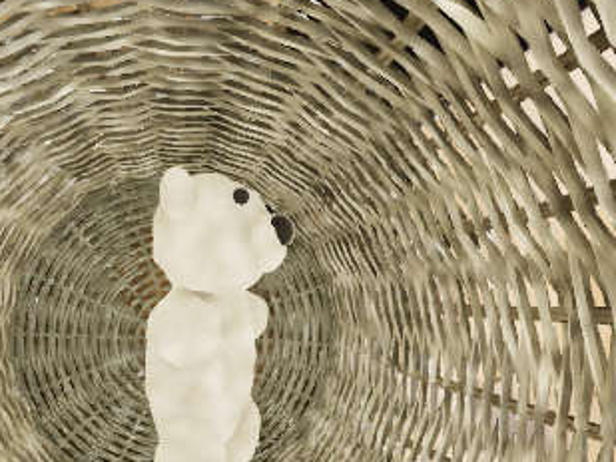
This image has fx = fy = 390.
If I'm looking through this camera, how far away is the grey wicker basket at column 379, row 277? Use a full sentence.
Along the camera's viewing axis, the grey wicker basket at column 379, row 277 is 181 mm out.
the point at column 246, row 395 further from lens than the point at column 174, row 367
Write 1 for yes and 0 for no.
1
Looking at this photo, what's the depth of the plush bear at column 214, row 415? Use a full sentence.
The plush bear at column 214, row 415 lies at roughly 134 mm from the camera.
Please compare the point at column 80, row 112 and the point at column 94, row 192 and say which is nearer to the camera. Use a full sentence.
Of the two, the point at column 80, row 112 and the point at column 94, row 192, the one nearest the camera is the point at column 80, row 112.
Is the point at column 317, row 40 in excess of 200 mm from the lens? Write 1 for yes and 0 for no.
0
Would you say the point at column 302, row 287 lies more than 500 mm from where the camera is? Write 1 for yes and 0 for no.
0
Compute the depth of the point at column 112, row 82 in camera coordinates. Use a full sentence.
The point at column 112, row 82 sits 128 mm from the camera.
